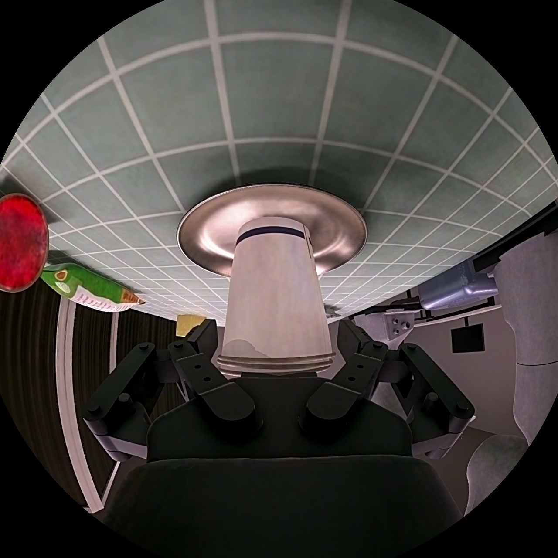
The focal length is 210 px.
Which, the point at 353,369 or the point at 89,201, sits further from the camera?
the point at 89,201

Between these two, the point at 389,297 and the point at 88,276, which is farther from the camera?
the point at 389,297

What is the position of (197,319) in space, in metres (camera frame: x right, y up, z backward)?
(-0.254, -0.126, -0.607)

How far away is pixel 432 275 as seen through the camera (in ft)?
0.847

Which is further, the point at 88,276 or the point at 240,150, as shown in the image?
the point at 88,276

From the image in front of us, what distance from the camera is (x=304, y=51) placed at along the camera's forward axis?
0.036 m

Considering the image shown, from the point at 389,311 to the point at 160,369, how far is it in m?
0.558

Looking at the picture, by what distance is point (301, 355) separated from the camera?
0.316ft

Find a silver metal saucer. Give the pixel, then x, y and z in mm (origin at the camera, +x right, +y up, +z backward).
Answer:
[198, 239], at (-61, 30, -147)

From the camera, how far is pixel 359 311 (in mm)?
575

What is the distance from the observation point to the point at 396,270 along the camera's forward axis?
0.787ft

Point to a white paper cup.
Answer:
(266, 288)

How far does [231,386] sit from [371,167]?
11.3cm

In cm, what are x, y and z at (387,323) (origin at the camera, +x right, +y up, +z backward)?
(30.4, -12.5, -52.0)

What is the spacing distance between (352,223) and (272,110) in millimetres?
89

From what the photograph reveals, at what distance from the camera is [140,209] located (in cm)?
11.0

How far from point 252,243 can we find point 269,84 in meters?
0.088

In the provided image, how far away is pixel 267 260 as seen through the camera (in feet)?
0.378

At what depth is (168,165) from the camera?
0.267 feet
